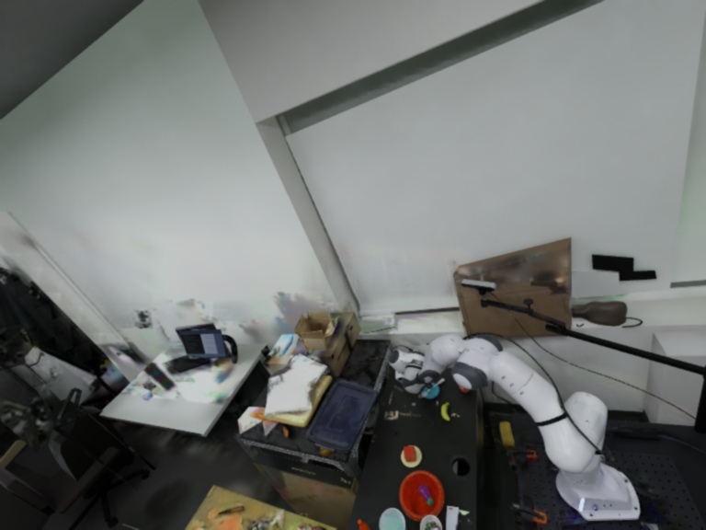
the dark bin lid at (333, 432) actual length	0.38 metres
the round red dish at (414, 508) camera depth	1.26 metres
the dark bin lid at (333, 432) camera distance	1.53 metres
